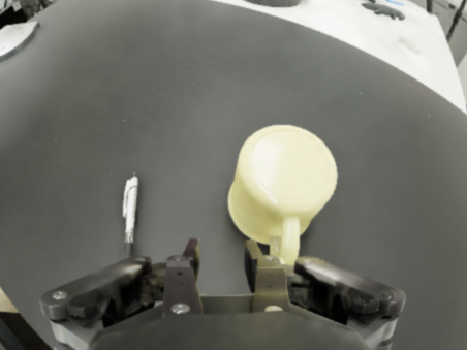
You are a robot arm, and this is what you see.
Estimate the distance from the fingertips to the yellow cup.
0.075 metres
How much left-right adjustment before the fingers are lined up with the surface at x=303, y=112?
0.117 metres to the right
How far ahead of the fingertips is the surface at x=63, y=275, measured along the gripper's pointing direction?
0.064 metres
How far are the fingers' ends from the surface at x=204, y=144?
0.175 metres
Compute the x-y correction (end-effector frame, no approach) needed to point the gripper at the surface at x=63, y=275.
0.176 metres to the left, 0.060 metres down
